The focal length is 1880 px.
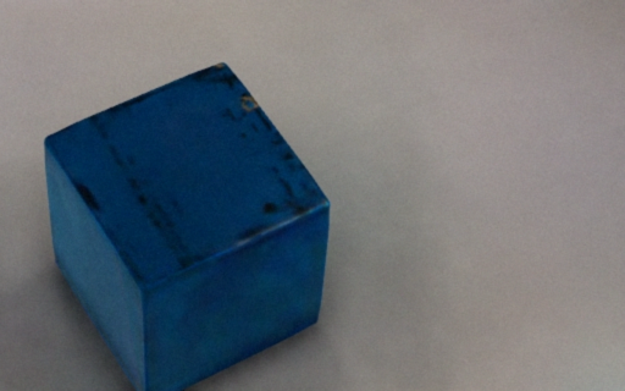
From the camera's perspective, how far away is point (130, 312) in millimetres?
428

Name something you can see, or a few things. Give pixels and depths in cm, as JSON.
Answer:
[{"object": "blue block", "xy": [200, 180], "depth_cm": 43.0}]

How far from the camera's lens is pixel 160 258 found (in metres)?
0.416

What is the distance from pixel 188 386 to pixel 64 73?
0.346ft

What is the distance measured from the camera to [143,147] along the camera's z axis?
1.426ft

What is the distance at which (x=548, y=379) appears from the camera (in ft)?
1.517

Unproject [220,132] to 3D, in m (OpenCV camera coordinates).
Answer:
(-0.022, -0.015, 0.438)

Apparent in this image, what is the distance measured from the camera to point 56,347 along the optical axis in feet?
1.509

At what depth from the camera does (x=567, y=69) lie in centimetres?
52.4

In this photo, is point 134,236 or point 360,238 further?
point 360,238

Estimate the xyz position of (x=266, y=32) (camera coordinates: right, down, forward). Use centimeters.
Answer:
(-1.3, -4.6, 52.6)

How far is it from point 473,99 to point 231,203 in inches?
4.42

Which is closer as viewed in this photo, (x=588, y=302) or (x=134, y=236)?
(x=134, y=236)

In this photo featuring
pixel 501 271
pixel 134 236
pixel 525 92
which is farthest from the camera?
pixel 525 92

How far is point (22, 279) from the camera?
47.2 cm

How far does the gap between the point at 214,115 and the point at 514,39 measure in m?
0.122

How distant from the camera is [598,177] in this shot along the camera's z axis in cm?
50.1

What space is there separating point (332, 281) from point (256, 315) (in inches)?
1.38
